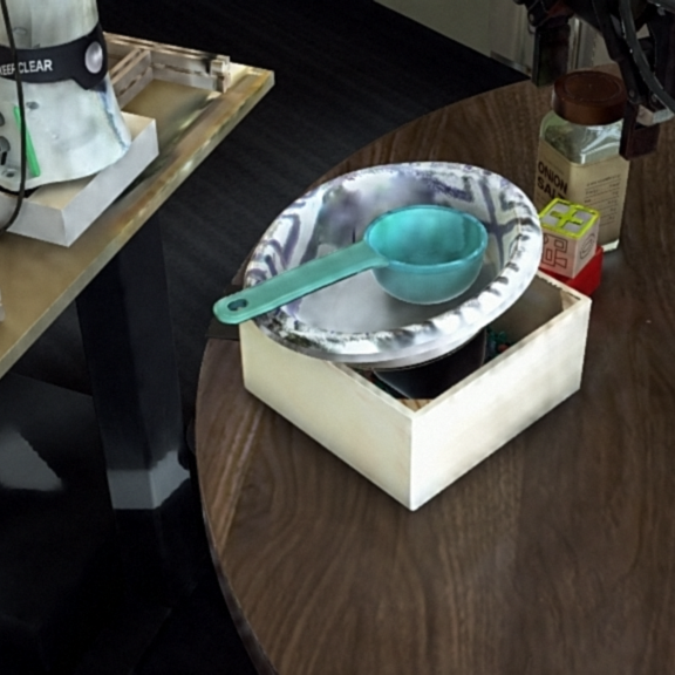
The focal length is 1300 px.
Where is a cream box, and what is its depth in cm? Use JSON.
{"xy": [456, 442], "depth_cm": 63.8}
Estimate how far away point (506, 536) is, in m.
0.628
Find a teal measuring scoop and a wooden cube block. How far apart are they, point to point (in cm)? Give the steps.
Teal measuring scoop: pixel (425, 258), depth ≈ 69.1 cm
Wooden cube block: pixel (566, 247), depth ≈ 72.9 cm
Difference across the image ≈ 8.2 cm
Depth difference = 72.9 − 69.1 = 3.8 cm
Distance = √(difference across the image² + depth difference²) = √(8.2² + 3.8²) = 9.0 cm
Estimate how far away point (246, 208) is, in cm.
270.0
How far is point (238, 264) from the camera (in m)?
2.546
